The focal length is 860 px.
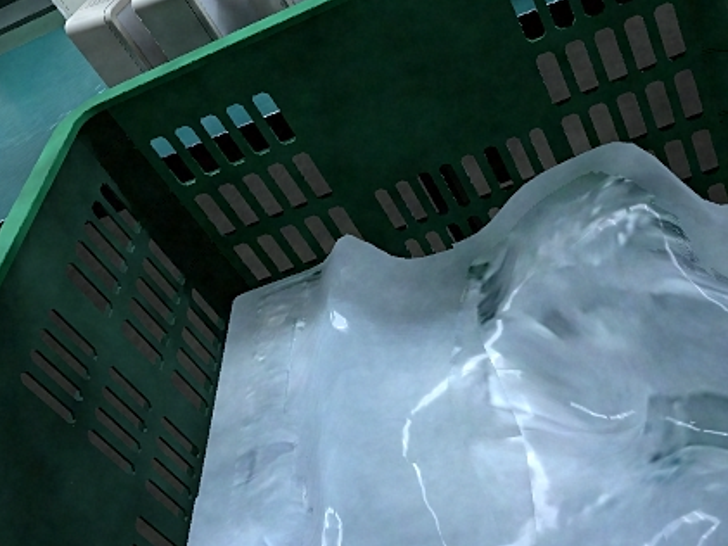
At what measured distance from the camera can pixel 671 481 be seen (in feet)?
1.699

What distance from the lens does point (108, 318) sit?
1.960ft

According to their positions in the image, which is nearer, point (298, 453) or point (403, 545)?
point (403, 545)

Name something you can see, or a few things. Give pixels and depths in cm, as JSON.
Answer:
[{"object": "translucent plastic bags", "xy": [668, 299], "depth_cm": 56.6}]

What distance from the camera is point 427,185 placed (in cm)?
121.4

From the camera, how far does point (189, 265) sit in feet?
2.371

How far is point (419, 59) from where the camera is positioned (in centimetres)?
60.8

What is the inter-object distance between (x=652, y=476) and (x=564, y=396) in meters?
0.097

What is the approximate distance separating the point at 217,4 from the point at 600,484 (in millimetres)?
471

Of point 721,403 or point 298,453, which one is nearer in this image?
point 721,403

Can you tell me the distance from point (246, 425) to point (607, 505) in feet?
0.853

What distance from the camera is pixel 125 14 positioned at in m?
0.712

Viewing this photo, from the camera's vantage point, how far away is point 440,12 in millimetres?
584

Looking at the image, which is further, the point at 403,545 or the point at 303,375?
the point at 303,375

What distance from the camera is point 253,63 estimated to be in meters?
0.613

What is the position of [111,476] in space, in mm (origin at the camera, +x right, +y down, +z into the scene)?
(-153, 123, 550)

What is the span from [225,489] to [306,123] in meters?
0.267

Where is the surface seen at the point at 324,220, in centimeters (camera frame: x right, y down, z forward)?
(-3.2, -4.4, 70.9)
